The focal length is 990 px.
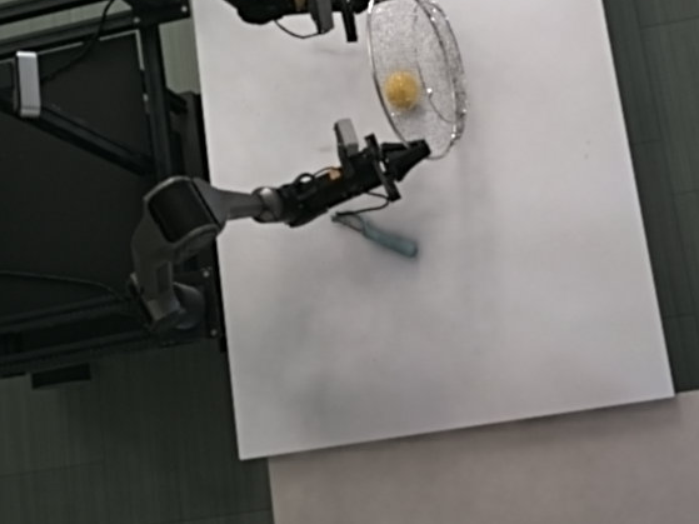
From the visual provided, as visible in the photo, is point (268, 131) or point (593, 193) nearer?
point (593, 193)

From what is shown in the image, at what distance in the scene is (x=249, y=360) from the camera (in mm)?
1748

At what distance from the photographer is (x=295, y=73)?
5.888ft

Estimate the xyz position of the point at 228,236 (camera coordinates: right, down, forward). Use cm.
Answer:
(-21.2, -4.6, 178.6)

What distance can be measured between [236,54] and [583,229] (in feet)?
2.328

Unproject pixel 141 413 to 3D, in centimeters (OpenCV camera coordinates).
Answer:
(-52.0, 38.1, 258.6)

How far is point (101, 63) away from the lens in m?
1.908

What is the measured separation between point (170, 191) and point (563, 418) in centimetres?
74.0

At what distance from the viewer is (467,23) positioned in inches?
68.11

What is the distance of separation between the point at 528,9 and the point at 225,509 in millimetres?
1459

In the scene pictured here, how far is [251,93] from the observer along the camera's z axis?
1810 mm

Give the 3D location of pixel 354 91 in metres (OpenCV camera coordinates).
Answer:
(0.011, -0.306, 1.764)

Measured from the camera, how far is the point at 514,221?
1667mm

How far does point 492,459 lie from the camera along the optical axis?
5.402ft

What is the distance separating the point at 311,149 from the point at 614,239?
0.557m

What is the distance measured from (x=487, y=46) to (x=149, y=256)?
0.707 meters

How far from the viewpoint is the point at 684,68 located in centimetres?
236.2

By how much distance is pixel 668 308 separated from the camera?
2.304m

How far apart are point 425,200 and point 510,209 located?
0.490ft
